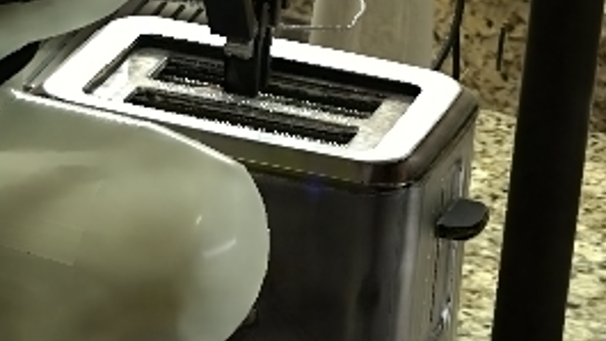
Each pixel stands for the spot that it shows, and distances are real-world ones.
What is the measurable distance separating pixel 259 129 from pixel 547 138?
78.7 cm

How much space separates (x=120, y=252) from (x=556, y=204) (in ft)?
0.82

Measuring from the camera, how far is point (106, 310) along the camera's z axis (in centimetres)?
159.0

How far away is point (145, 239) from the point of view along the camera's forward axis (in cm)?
157.9

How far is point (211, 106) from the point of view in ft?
7.17

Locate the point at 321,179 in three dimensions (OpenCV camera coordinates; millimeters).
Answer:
(11, 5, 2080)

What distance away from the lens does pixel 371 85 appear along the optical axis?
7.263 ft

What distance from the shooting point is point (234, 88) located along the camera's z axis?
2196 millimetres

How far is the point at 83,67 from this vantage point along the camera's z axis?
2185mm

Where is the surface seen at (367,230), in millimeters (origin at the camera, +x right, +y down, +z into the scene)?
(38, 35, 2085)

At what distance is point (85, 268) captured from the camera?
5.197 ft

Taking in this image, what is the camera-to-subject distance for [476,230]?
84.55 inches

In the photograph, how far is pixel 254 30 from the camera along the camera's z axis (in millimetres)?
2158

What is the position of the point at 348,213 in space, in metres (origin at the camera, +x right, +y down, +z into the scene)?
(0.027, 0.025, 2.083)
